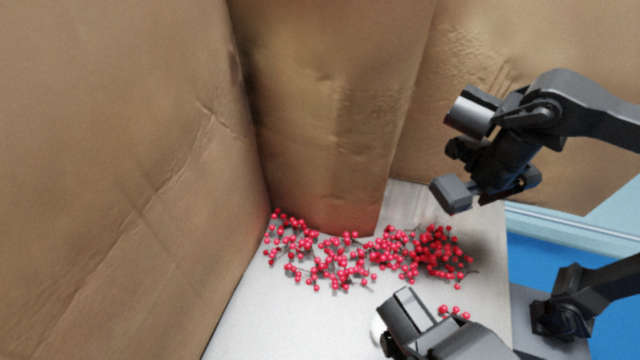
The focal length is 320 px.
[INFO] the berry spray at (307, 244) camera distance (centimeters): 68.4
[INFO] pixel (589, 0)–pixel (256, 261) distance (centimeters): 74.7
[INFO] farther from viewpoint pixel (82, 106) vs pixel (491, 204): pixel (491, 204)
[INFO] distance camera to pixel (589, 0) (centimeters): 46.5
[INFO] point-to-point distance the berry spray at (307, 244)–pixel (51, 296) (centimeters): 45.8
[INFO] depth reading for pixel (51, 296) (centimeters): 27.8
[INFO] Distance (pixel (91, 56), pixel (474, 273)) (centimeters): 75.4
